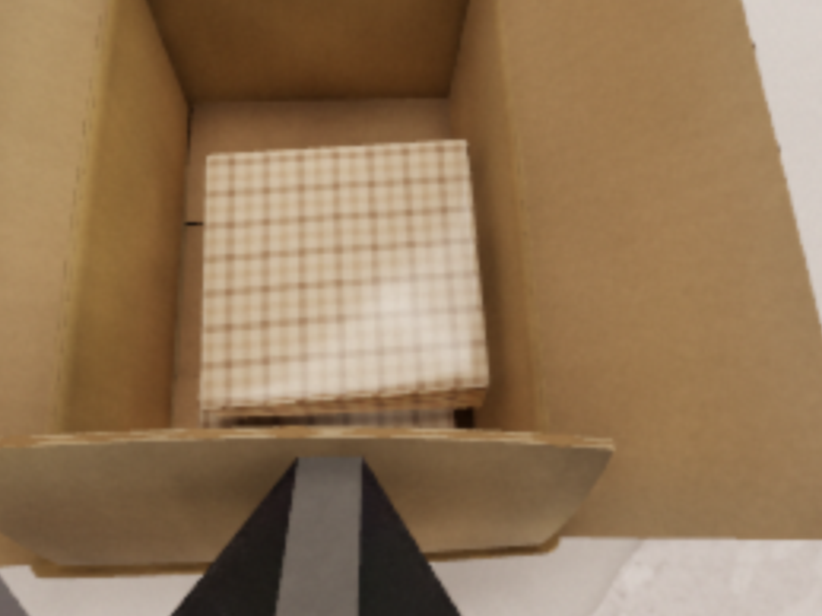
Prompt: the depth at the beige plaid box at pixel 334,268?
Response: around 22.9 centimetres

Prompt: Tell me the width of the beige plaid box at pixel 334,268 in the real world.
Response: around 10.2 centimetres

